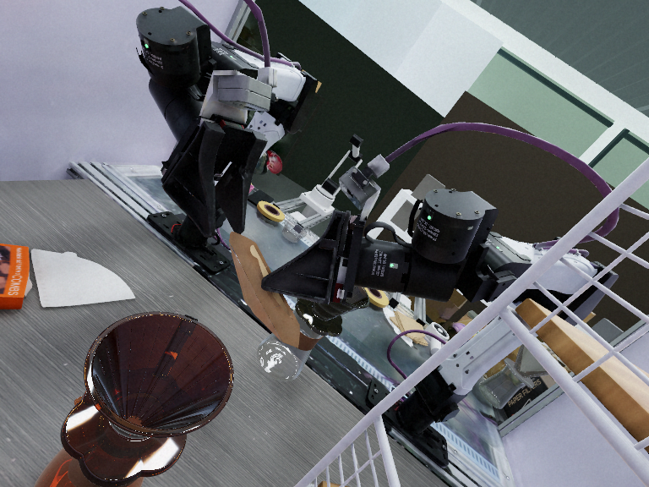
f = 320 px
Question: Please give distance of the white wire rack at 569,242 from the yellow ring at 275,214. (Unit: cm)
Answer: 99.4 cm.

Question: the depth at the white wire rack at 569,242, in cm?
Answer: 11.4 cm.

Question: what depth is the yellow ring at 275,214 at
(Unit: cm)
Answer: 107.0 cm.

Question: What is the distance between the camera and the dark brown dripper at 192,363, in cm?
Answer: 28.4 cm.

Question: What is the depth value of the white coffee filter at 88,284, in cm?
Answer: 49.4 cm.

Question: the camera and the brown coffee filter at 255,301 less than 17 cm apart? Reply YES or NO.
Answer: NO.

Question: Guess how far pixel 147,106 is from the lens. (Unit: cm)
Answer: 79.0 cm.

